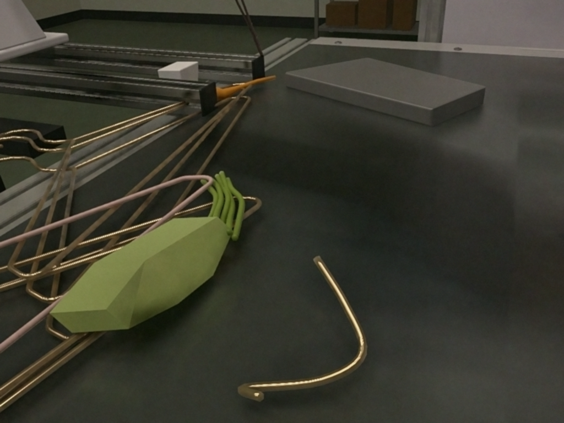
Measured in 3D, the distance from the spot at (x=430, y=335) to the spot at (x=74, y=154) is 377 mm.
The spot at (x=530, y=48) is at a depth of 768 mm.
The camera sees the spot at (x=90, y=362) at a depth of 257 mm.
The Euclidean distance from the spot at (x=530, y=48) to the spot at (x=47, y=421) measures 785 mm.
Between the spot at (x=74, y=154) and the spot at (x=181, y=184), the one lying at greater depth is the spot at (x=74, y=154).
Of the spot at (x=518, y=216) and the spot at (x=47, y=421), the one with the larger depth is the spot at (x=518, y=216).
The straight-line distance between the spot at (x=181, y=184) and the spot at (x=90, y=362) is 191 mm.
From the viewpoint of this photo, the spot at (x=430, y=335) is 265 mm away.
